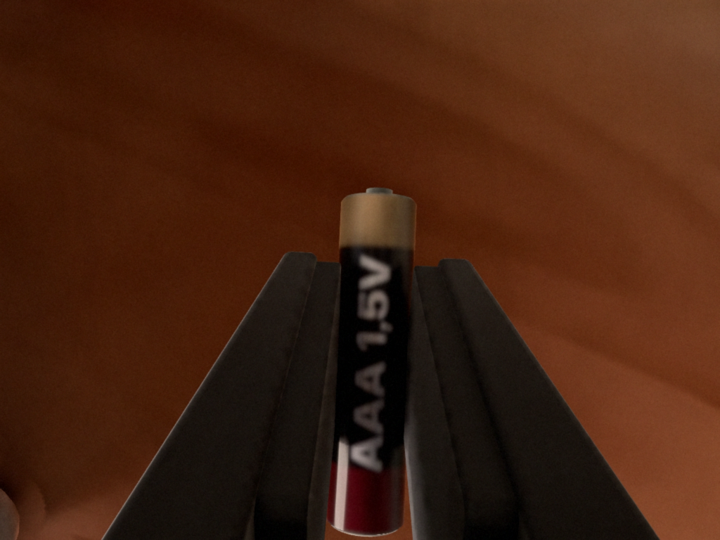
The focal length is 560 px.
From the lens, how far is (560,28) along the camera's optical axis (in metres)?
0.14

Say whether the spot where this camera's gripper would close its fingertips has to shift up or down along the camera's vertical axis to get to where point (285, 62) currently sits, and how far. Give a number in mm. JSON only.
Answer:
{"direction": "up", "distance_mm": 62}

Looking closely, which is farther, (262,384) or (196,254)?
(196,254)

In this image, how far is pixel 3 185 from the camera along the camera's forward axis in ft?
0.48

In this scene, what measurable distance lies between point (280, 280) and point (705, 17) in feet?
0.48

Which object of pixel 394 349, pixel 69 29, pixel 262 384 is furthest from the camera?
pixel 69 29

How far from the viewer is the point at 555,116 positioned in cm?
15.1

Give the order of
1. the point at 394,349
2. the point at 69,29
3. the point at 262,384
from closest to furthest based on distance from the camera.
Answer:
the point at 262,384, the point at 394,349, the point at 69,29

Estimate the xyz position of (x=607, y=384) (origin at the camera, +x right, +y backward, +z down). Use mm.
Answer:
(79, -178, 37)

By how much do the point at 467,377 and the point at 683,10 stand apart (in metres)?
0.15

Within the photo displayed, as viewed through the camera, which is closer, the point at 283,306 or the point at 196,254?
the point at 283,306

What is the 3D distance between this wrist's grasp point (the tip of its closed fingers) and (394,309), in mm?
6

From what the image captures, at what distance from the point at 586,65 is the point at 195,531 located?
0.15 metres

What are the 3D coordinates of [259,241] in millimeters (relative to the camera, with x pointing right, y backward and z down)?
(-28, -156, -8)

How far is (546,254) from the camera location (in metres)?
0.16

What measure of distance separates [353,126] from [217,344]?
7.4cm

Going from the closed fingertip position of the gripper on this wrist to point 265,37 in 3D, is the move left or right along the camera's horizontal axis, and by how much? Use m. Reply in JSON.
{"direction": "left", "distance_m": 0.026}

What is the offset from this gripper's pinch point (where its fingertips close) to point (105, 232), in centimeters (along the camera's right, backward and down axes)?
(-7.1, -7.9, -2.0)

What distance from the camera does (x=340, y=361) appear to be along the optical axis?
0.236 ft

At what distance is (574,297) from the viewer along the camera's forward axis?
168 mm

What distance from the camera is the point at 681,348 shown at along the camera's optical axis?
17.6 centimetres

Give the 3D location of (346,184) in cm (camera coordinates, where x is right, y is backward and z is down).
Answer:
(-0.4, -15.3, -2.3)

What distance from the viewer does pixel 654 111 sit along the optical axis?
6.01 inches

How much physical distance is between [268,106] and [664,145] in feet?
0.36

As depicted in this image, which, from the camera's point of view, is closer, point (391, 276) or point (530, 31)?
point (391, 276)

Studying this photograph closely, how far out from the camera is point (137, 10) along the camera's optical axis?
13.6 cm

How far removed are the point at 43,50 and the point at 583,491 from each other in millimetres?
154
